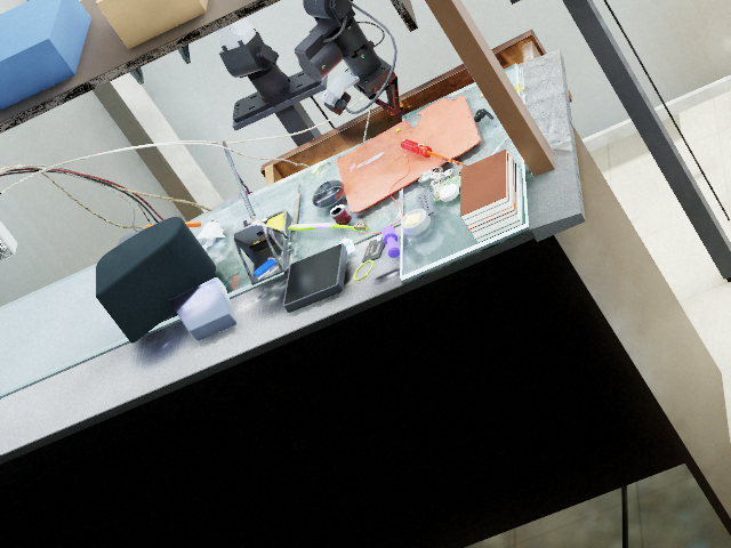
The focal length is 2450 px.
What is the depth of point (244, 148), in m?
5.754
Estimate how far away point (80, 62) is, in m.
4.008
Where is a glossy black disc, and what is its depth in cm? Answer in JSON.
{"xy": [323, 194], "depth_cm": 444.3}
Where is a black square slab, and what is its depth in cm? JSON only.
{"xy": [304, 290], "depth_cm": 426.8}
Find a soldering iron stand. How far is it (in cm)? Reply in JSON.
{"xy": [252, 234], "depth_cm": 439.4}
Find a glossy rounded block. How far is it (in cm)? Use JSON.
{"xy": [213, 311], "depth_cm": 434.5}
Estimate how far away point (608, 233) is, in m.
4.447
